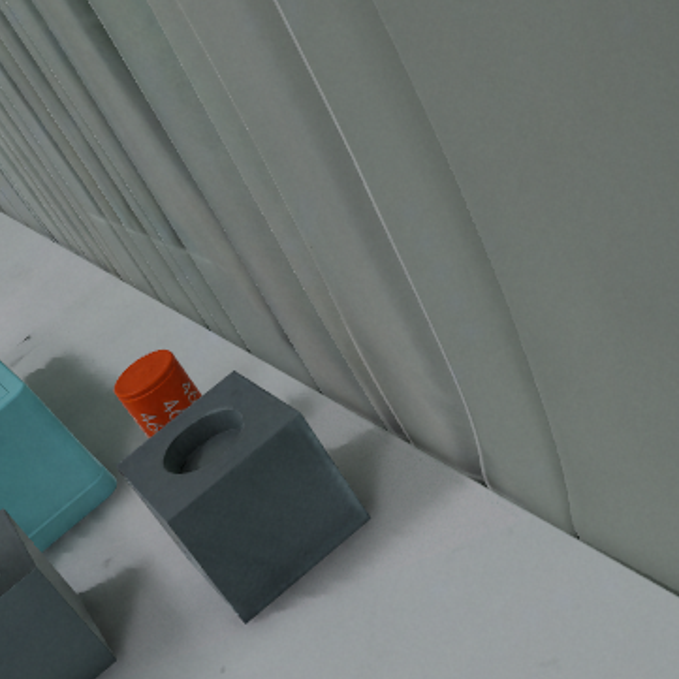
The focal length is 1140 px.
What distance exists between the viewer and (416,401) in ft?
2.01

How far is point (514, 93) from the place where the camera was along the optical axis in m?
0.34

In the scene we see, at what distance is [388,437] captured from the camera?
0.69m

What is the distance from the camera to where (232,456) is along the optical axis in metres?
0.59

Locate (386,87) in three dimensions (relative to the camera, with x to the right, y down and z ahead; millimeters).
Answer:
(15, -88, 406)

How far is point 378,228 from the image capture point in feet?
1.66

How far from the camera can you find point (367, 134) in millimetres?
442

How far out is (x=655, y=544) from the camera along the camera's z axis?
486mm

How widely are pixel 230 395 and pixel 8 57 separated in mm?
401

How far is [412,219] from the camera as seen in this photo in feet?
1.51

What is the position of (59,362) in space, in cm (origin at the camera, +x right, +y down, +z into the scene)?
(-26.3, 2.1, 104.6)

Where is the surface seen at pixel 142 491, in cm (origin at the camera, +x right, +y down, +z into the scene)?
(-10.7, 8.3, 61.0)

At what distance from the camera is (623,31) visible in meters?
0.29
